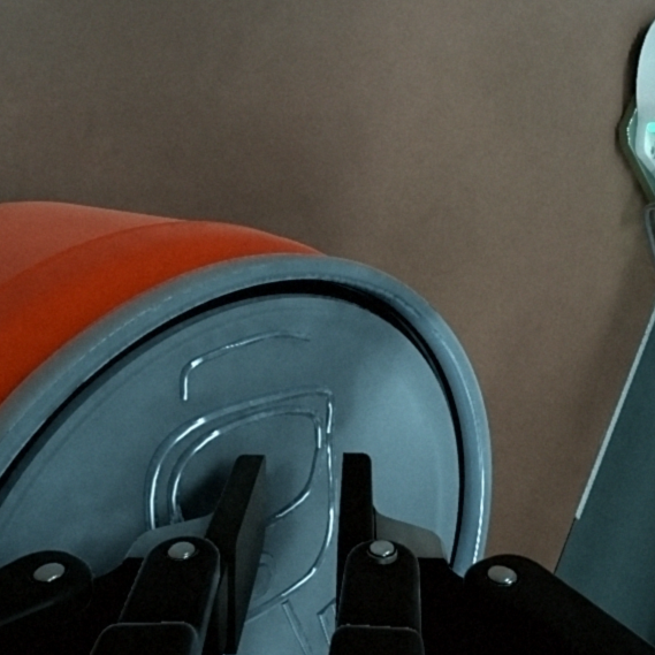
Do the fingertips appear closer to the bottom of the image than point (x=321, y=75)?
yes
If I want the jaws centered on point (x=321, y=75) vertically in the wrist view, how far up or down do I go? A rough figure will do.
up by 0.12 m
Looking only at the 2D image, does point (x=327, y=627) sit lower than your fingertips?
yes
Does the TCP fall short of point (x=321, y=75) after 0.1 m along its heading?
yes
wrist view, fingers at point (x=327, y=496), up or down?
down
